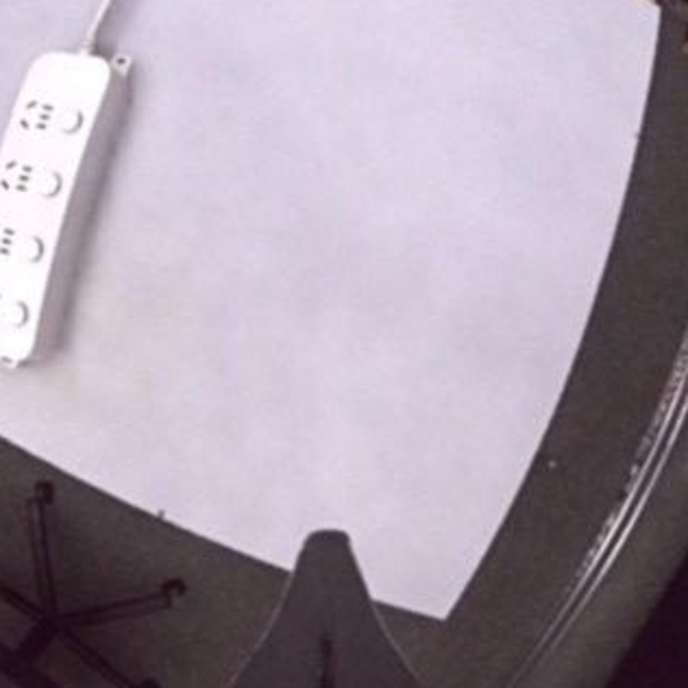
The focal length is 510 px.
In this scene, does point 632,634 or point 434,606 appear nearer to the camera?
point 434,606

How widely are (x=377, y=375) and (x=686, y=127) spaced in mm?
1159

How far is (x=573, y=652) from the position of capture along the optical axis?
3.517 ft

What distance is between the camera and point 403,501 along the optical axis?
317 millimetres

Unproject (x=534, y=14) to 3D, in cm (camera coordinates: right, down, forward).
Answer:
(14.0, -23.1, 28.8)

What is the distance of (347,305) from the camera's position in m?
0.30

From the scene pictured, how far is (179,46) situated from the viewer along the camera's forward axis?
0.934ft

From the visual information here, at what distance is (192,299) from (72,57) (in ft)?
0.59

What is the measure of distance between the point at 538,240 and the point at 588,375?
808 mm

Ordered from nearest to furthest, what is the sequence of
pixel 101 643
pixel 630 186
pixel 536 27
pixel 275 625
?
1. pixel 275 625
2. pixel 536 27
3. pixel 630 186
4. pixel 101 643

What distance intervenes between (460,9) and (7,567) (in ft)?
4.72

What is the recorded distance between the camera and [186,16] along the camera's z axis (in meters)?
0.28

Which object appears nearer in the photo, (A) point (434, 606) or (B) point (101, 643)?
(A) point (434, 606)

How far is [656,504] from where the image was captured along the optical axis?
1033 millimetres

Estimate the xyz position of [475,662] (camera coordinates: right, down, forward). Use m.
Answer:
(0.341, 0.794, 1.063)

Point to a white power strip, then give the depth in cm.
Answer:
(70, 101), 25.7 cm

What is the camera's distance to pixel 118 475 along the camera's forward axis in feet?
1.03

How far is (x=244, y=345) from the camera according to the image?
306mm
